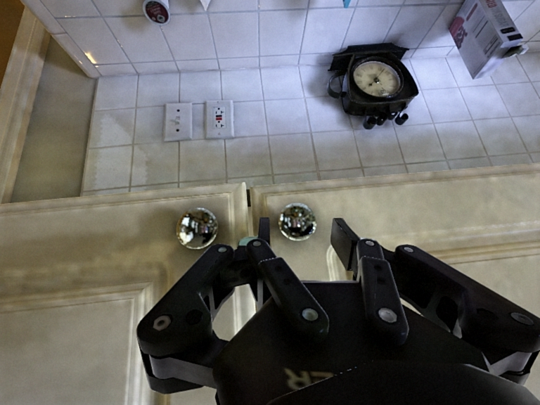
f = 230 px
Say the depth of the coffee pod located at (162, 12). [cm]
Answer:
The coffee pod located at (162, 12) has a depth from the camera of 44.5 centimeters.
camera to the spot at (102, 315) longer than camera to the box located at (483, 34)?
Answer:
no
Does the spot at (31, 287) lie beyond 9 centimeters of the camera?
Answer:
yes
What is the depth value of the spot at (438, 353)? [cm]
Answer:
The range from the camera to the spot at (438, 353) is 6.8 centimeters.
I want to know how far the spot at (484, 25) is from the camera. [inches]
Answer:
In camera coordinates, the spot at (484, 25) has a depth of 19.2 inches.
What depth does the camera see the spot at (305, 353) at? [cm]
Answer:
In this image, the depth of the spot at (305, 353) is roughly 6.8 centimeters.
